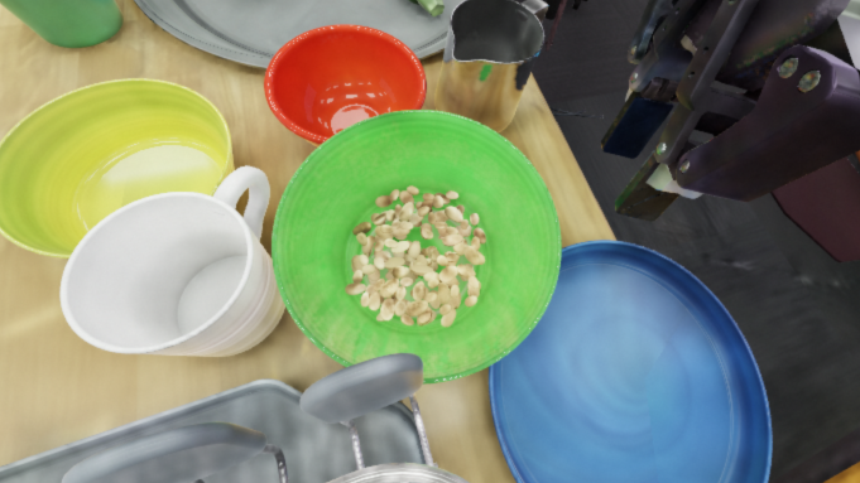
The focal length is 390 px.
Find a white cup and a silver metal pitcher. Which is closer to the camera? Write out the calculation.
White cup: at (177, 279), depth ≈ 23.1 cm
Silver metal pitcher: at (480, 57), depth ≈ 33.8 cm
Depths: 23.1 < 33.8
Closer to the camera: white cup
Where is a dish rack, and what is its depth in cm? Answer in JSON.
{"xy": [188, 453], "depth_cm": 11.0}
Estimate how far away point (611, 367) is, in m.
0.262
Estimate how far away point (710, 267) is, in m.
1.197
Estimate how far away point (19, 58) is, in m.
0.294
